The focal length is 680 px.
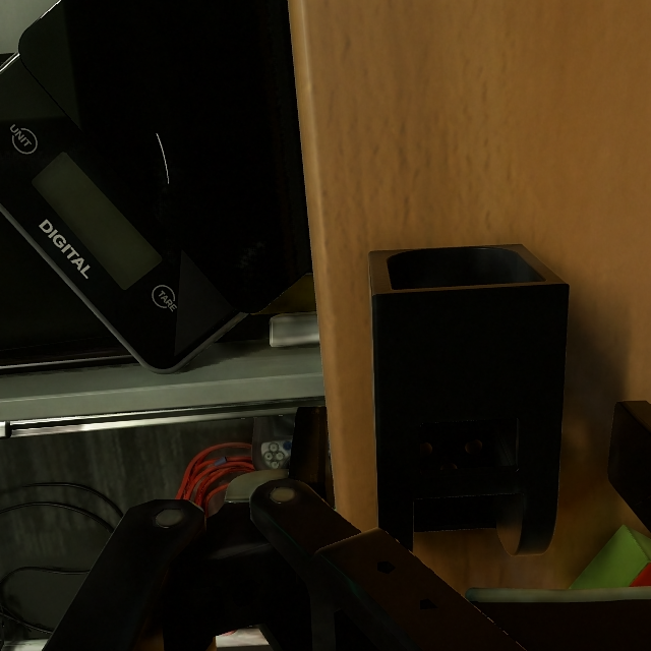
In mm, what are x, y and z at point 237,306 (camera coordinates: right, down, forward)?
(-39, -8, 302)

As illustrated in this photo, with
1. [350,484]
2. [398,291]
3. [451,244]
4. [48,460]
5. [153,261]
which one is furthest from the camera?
[48,460]

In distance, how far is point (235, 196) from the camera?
29.3 centimetres

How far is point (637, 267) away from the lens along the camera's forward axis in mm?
190

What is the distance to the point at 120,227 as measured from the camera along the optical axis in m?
0.301

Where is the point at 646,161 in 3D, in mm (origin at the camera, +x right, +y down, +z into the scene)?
(86, -44, 182)

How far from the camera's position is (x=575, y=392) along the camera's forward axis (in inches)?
7.93

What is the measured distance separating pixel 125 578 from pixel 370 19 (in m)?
0.143

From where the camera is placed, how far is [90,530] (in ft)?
4.310

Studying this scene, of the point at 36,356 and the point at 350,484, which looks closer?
the point at 350,484

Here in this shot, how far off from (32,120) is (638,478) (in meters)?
0.269

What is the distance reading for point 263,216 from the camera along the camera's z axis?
0.972ft

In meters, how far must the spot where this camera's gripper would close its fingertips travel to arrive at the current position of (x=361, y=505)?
0.060

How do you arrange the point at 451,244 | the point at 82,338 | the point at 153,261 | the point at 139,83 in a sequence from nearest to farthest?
1. the point at 451,244
2. the point at 139,83
3. the point at 153,261
4. the point at 82,338

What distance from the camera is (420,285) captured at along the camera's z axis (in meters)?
0.190

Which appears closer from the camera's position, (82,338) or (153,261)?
(153,261)

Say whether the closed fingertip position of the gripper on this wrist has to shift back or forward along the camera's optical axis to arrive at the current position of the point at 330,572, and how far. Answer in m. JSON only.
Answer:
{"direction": "back", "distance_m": 0.078}

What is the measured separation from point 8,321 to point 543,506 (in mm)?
265

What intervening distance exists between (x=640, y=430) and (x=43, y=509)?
1.349 metres

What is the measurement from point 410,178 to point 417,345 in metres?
0.056

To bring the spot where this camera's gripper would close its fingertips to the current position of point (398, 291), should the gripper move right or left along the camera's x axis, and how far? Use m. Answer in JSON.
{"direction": "left", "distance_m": 0.018}

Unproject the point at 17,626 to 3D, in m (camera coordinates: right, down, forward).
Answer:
(-0.629, 0.615, 1.385)

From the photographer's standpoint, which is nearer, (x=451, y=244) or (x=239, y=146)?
(x=451, y=244)

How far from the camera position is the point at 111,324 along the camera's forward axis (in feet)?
1.016

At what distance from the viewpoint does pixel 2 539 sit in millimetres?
1325

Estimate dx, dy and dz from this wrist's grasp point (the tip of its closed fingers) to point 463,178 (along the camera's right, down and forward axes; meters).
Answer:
(0.003, -0.065, 0.015)

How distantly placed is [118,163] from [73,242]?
4.3 cm
